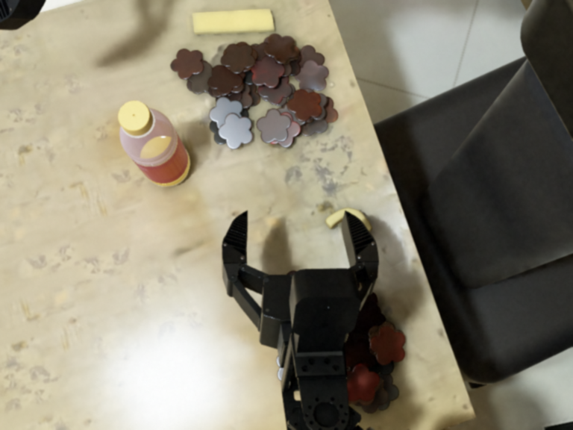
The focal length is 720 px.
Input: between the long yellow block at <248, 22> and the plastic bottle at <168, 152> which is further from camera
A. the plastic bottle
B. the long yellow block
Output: B
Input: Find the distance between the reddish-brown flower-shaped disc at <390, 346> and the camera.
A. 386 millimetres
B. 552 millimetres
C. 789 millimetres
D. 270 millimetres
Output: C
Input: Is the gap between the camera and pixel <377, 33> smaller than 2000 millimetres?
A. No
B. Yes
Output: B
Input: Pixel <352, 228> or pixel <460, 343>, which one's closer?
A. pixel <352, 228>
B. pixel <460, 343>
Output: A
